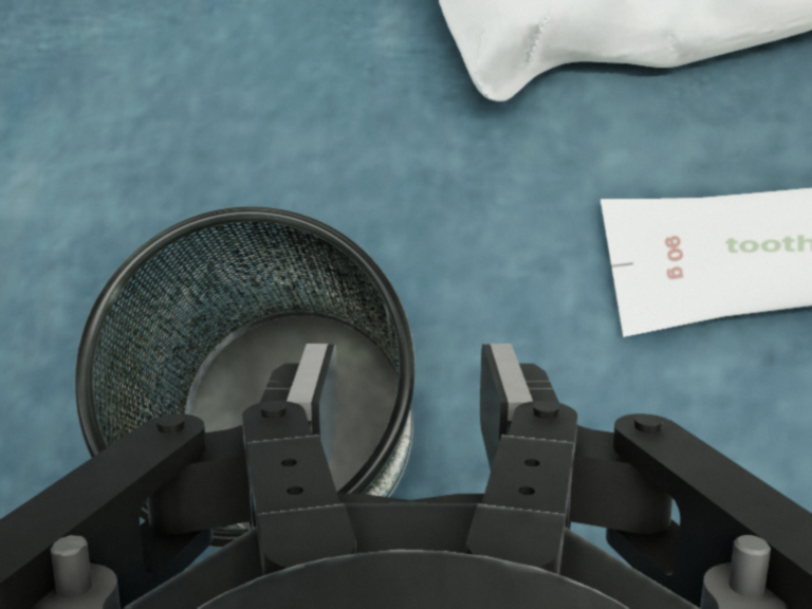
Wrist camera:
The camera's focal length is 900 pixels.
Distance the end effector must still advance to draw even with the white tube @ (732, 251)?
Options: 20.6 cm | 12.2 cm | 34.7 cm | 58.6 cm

12.2 cm

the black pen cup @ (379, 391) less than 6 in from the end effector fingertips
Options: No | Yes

Yes

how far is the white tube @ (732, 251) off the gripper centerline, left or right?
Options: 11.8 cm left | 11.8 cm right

11.8 cm right

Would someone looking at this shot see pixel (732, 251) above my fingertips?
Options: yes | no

yes

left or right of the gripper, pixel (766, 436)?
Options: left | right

right

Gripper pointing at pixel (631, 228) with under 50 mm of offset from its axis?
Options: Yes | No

No

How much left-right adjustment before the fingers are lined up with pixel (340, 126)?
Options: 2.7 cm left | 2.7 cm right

2.7 cm left

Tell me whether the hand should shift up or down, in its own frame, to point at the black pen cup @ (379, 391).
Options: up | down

down

